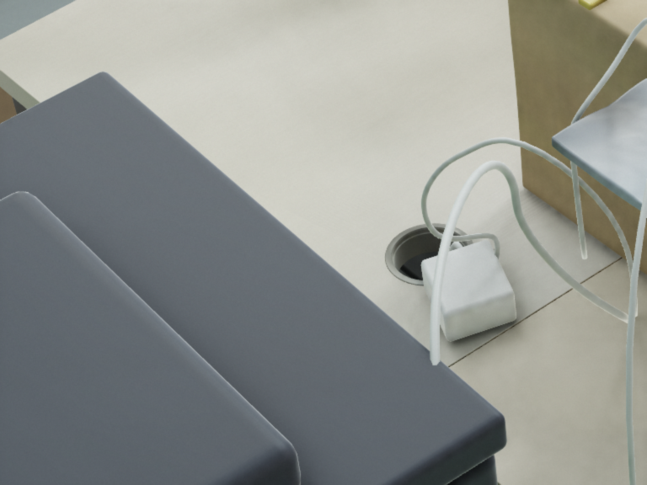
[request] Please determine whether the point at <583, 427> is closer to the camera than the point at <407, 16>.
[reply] yes
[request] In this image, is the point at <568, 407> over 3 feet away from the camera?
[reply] yes
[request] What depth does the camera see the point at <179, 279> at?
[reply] 5 feet.
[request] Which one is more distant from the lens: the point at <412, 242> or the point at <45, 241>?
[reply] The point at <412, 242>.
